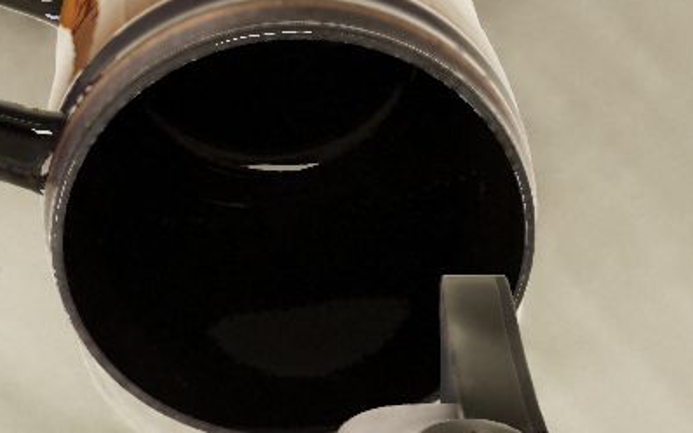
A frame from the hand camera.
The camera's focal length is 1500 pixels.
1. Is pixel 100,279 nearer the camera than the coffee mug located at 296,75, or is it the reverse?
pixel 100,279
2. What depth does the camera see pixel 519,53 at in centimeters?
roughly 36 centimetres
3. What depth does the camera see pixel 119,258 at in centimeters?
roughly 31 centimetres
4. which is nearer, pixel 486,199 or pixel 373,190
pixel 486,199
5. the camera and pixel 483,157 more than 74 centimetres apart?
nope
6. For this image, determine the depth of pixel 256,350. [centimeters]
roughly 31 centimetres
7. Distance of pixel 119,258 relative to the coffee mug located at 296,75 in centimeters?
roughly 7 centimetres
